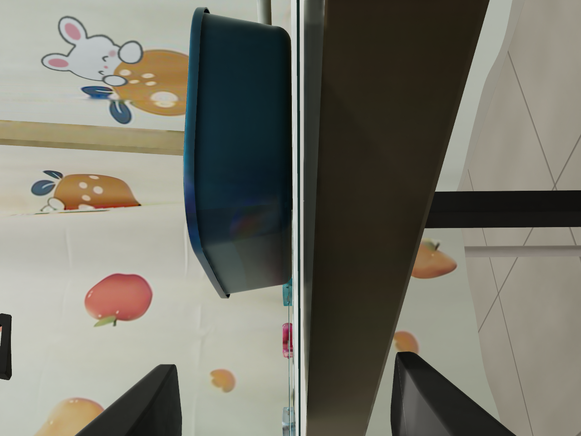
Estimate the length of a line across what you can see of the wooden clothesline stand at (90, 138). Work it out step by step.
Actual size ≈ 2.9 cm
Edges: (90, 150), (92, 125)
Size in pixels = √((92 - 90)² + (150 - 125)²) = 25 px
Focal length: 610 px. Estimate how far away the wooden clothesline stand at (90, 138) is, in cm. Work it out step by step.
Depth = focal length × actual size / size in pixels = 610 × 2.9 / 25 = 70.8 cm
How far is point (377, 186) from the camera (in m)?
0.091
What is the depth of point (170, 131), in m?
0.702
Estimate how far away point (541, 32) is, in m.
1.807
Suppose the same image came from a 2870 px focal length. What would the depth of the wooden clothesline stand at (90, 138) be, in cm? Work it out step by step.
Depth = focal length × actual size / size in pixels = 2870 × 2.9 / 25 = 332.9 cm
